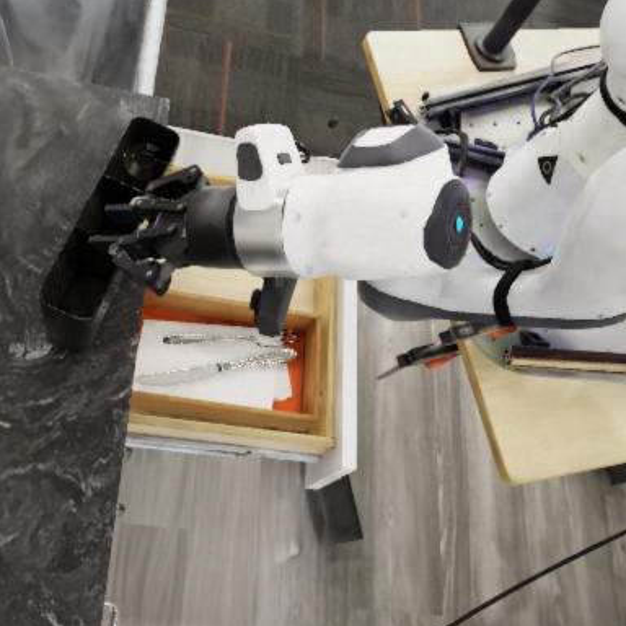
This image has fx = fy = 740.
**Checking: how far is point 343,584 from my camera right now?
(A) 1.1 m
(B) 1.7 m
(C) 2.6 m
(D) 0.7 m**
B

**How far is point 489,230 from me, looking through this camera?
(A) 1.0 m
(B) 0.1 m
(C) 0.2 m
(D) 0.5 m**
A

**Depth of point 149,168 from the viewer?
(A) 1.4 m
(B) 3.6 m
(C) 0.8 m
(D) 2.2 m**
C

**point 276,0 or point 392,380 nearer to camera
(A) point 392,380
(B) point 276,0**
A

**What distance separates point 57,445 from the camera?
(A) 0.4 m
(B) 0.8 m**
B

